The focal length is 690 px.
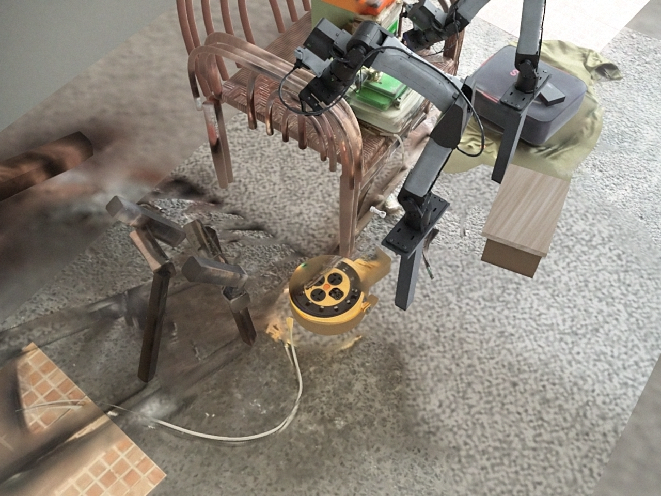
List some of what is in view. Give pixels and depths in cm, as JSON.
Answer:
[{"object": "black block", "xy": [551, 97], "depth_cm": 238.4}, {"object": "yellow extension cord reel", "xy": [333, 288], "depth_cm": 203.8}, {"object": "wooden structure", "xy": [518, 210], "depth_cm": 209.5}]

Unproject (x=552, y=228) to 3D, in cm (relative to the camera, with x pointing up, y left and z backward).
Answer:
(5.9, -66.1, -205.6)

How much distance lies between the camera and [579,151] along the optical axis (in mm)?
2458

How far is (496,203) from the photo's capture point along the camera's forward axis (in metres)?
2.112

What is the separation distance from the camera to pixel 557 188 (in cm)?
214.4

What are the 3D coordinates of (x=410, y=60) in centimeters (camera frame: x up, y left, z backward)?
(37.3, -16.0, -137.6)

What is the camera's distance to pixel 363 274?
2.071m

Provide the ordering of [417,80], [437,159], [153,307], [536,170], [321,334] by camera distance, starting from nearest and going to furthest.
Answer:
[417,80] < [437,159] < [153,307] < [321,334] < [536,170]

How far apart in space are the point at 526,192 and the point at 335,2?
2.717ft

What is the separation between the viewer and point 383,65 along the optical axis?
1.385 m

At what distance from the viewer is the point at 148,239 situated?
179.0cm

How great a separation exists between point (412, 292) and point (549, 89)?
3.072 feet

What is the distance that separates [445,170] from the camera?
2.417 m

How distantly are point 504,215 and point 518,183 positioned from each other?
142 mm

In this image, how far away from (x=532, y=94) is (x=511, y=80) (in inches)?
18.71

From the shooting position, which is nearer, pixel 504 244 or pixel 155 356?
pixel 155 356

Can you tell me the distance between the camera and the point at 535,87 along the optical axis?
2.015 m

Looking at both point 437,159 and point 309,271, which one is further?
point 309,271
